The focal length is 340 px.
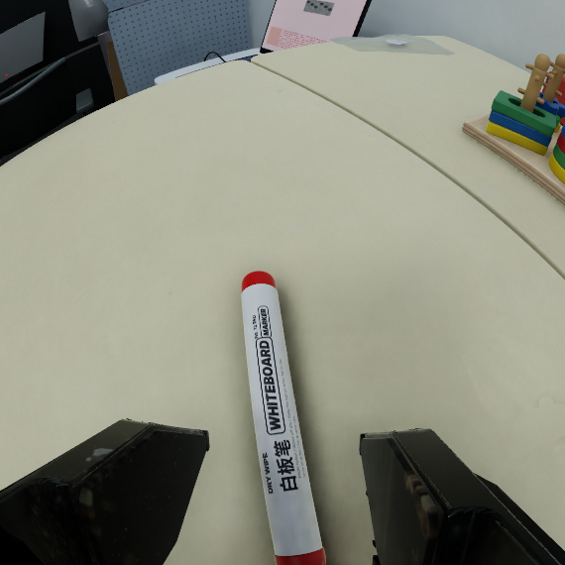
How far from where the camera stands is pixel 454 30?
419mm

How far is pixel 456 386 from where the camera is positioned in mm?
112

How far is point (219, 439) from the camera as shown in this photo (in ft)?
0.36

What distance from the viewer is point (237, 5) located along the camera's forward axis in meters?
0.89

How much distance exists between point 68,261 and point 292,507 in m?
0.17

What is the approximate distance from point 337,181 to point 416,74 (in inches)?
8.93

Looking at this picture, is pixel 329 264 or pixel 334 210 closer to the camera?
pixel 329 264

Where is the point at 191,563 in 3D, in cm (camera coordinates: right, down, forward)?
(-3.3, 9.4, 8.3)

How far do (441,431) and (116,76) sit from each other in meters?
1.26

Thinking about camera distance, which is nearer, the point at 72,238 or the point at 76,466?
the point at 76,466

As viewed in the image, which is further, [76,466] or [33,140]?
[33,140]

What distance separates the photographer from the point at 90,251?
16.9cm

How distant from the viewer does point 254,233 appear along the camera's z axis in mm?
164

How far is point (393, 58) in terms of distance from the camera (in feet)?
1.06

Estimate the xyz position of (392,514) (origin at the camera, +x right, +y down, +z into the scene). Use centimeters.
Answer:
(1.7, 3.7, 4.3)

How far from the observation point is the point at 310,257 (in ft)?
0.50

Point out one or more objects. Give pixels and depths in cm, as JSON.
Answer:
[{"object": "clear plastic bag", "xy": [424, 47], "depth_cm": 35.7}, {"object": "sorter disc", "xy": [564, 175], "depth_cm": 16.0}, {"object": "wooden shape sorter", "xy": [537, 173], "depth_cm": 17.4}, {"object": "whiteboard marker", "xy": [295, 512], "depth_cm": 8.1}, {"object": "sorter bar", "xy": [510, 107], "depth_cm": 17.3}]

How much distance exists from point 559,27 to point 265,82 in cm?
44.0
